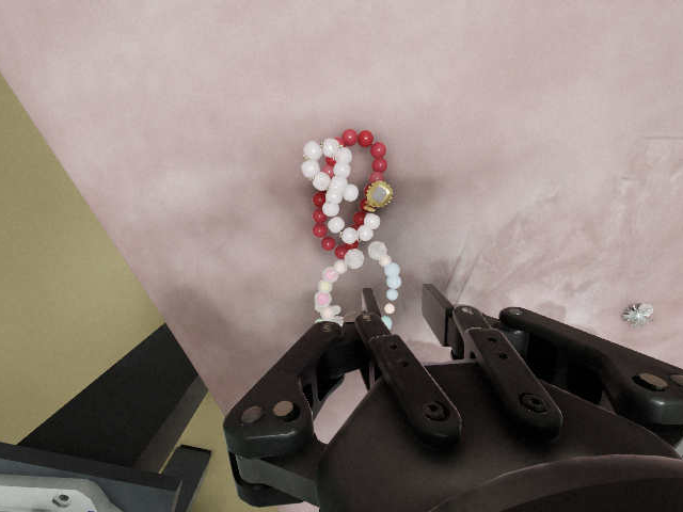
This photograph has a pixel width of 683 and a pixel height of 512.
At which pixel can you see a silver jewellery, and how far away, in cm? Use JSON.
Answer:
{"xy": [647, 312], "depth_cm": 20.4}

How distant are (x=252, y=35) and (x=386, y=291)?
0.588ft

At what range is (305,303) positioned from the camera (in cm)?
19.7

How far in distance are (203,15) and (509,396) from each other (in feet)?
0.730

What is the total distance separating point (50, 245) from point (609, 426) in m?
1.063

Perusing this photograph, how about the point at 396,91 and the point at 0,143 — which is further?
the point at 0,143

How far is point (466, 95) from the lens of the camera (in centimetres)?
16.2

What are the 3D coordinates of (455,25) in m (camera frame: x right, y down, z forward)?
(0.066, -0.133, 0.153)

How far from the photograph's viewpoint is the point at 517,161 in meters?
0.172

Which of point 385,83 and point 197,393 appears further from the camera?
point 197,393

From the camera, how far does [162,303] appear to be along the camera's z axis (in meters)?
0.207

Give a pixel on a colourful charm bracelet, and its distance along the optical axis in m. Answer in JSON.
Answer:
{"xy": [323, 298], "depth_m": 0.182}

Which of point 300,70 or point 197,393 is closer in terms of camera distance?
point 300,70

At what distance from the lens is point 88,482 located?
23.9 centimetres

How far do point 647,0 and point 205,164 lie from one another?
0.271 meters

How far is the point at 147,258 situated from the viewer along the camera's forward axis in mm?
191

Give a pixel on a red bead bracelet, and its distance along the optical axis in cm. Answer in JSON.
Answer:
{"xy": [377, 168], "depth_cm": 16.4}

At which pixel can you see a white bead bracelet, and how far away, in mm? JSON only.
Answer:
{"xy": [340, 155], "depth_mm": 154}

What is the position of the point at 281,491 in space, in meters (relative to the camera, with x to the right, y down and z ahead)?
(-0.016, 0.064, 0.072)

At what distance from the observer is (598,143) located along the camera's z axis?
0.168 m

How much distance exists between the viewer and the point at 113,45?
151mm
